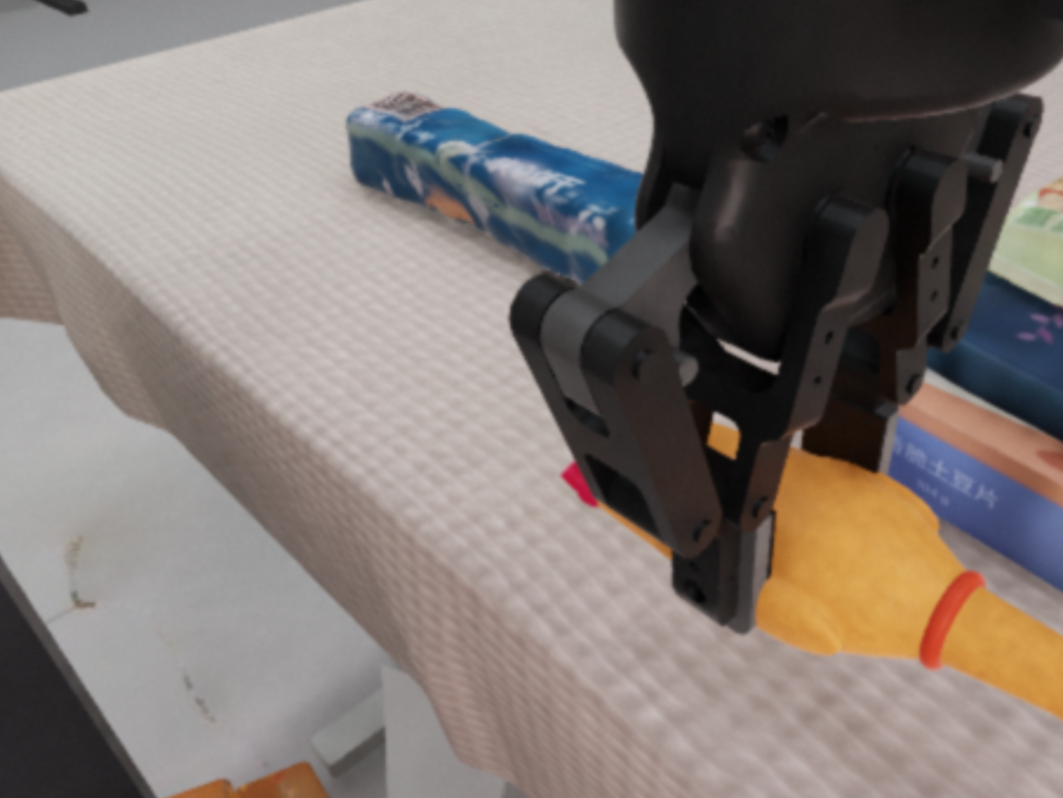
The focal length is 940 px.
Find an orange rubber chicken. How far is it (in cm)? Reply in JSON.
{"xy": [880, 596], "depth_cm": 20.3}
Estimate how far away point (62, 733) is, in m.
0.453
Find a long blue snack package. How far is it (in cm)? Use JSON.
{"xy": [445, 168], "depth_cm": 45.5}
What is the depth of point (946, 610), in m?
0.199
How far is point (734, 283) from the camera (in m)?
0.153
